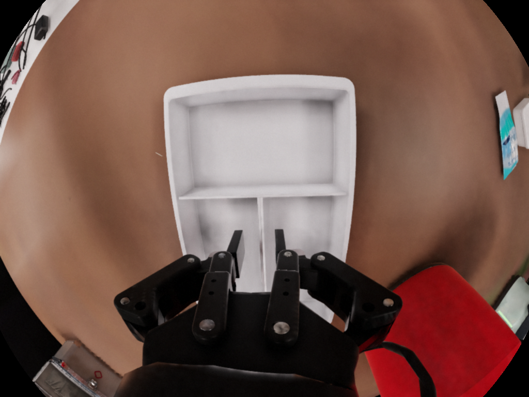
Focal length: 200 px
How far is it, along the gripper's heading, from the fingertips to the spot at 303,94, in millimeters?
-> 15 millimeters
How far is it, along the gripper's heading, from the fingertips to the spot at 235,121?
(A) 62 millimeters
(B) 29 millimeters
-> (B) 29 millimeters
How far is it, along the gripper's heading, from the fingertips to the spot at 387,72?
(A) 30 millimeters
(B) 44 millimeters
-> (A) 30 millimeters
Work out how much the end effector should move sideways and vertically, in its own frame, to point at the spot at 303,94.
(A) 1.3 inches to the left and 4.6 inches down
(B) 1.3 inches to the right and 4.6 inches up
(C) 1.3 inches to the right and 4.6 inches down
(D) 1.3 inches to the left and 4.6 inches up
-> (B) 1.3 inches to the right and 4.6 inches up
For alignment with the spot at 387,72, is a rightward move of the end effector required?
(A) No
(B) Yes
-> (B) Yes
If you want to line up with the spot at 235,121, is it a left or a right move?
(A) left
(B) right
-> (A) left
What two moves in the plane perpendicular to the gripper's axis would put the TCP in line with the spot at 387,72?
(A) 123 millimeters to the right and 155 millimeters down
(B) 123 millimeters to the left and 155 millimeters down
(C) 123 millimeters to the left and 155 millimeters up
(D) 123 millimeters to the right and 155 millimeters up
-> (D) 123 millimeters to the right and 155 millimeters up
